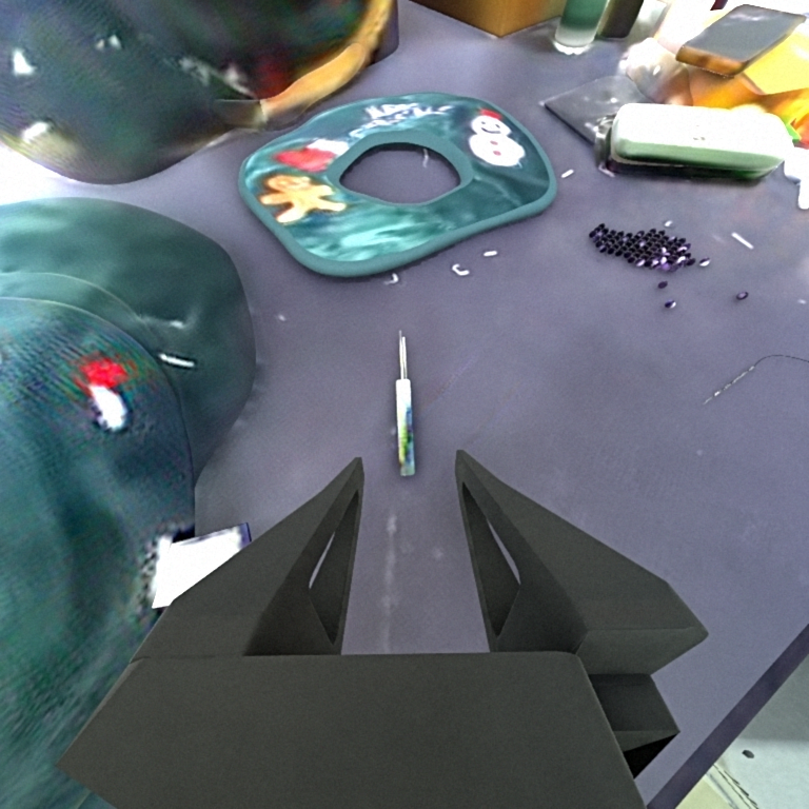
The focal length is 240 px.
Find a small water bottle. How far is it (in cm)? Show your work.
Pixel: (572, 21)
Edge pixels: (561, 15), (598, 27)
Size in pixels = sqrt((598 - 561)**2 + (27 - 15)**2) = 39 px
Actual size ~ 5.5 cm
Depth = focal length * actual size / size in pixels = 240 * 5.5 / 39 = 33.8 cm
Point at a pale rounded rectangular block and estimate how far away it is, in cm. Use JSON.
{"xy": [756, 145], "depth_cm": 23.1}
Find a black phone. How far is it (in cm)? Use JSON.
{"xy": [736, 54], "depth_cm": 24.6}
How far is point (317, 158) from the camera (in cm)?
26.1
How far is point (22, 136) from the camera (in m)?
0.273
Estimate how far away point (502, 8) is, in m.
0.356
